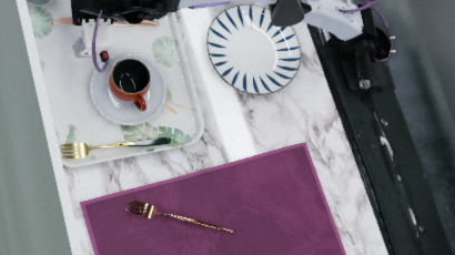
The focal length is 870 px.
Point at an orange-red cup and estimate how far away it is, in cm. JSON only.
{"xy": [128, 77], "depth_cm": 174.4}
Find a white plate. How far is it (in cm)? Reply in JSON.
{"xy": [241, 34], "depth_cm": 186.3}
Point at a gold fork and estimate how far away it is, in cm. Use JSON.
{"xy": [147, 142], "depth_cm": 171.7}
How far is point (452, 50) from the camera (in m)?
2.013
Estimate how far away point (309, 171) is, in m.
1.805
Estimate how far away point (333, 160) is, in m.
1.832
